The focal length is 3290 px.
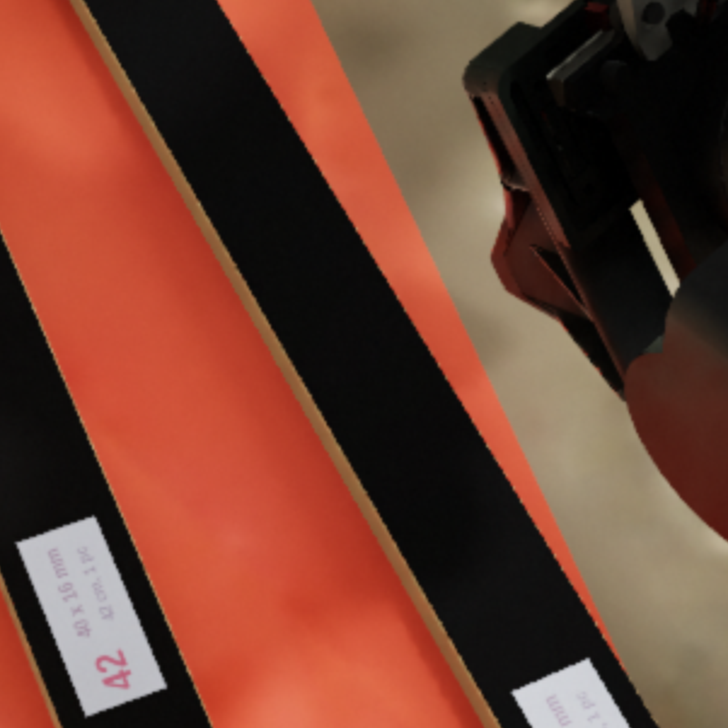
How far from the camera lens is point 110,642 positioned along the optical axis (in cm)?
93.4

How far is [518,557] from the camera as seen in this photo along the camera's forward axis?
0.95 metres

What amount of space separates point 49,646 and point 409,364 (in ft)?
0.46

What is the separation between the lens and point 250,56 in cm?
105.8

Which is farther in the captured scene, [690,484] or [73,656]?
[73,656]

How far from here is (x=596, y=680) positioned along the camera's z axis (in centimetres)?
92.1

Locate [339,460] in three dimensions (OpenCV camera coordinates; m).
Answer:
(-0.007, 0.029, 0.976)

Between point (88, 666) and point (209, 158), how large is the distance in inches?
7.30

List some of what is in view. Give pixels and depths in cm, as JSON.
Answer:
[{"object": "black wooden slat", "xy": [284, 235], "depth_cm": 101.6}]

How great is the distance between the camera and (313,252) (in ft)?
3.32

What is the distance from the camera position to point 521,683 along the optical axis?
36.30 inches

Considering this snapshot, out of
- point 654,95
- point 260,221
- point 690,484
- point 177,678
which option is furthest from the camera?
point 260,221

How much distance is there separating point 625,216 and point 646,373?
113 millimetres

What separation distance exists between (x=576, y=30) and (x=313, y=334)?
256mm

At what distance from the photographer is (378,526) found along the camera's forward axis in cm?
96.0

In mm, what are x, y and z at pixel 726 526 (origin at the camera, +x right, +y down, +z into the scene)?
(76, 34, 690)

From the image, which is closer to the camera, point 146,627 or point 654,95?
point 654,95

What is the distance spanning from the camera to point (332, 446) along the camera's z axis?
0.98 meters
